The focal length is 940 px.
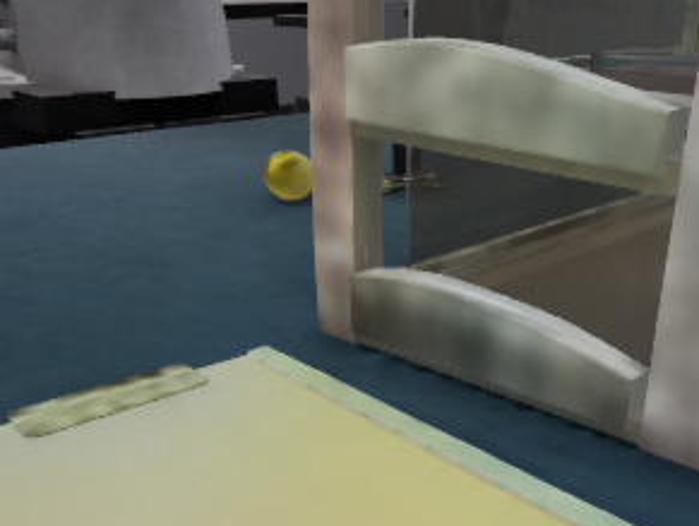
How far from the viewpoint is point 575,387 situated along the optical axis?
0.699ft

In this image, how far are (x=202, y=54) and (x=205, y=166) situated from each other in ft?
0.62

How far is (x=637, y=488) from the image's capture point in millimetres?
189

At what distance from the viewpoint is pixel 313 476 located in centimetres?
19.3

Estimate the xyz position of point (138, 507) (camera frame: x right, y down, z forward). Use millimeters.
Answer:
(-40, 48, 186)

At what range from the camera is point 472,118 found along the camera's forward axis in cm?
21.9

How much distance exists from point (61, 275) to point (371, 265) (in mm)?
131

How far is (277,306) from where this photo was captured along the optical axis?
30.7 centimetres

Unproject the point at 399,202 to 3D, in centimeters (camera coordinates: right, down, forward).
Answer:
(2.4, -2.7, 43.7)

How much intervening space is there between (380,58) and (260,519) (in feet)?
0.38

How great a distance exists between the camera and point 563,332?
21.6 cm

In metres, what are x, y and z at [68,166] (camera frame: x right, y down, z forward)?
(-0.143, -0.048, 0.525)

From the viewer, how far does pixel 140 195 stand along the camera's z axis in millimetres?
460

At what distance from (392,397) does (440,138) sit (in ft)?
0.22

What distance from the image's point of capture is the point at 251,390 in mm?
236

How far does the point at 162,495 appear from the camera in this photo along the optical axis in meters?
0.19
